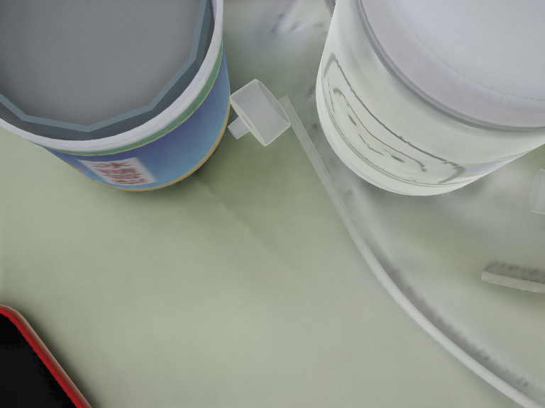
> The spot at <530, 144> or the small plug at <258, 120>, which one's closer? Answer in a sentence.
Comparing the small plug at <258, 120> with the spot at <530, 144>, the nearer to the camera is the spot at <530, 144>.
> The spot at <354, 119> or the spot at <452, 305>, which one's closer? Answer in a sentence.
Comparing the spot at <452, 305> with the spot at <354, 119>, the nearer to the camera is the spot at <354, 119>.
> The spot at <71, 71> or the spot at <108, 261>, which one's closer? Answer in a sentence.
Comparing the spot at <108, 261> with the spot at <71, 71>, the nearer to the camera is the spot at <71, 71>.
> From this vantage point, how far off is the spot at <270, 16> (m)? Answer in a sentence.
Seen from the camera, the spot at <270, 16> lies at a depth of 0.365 meters.
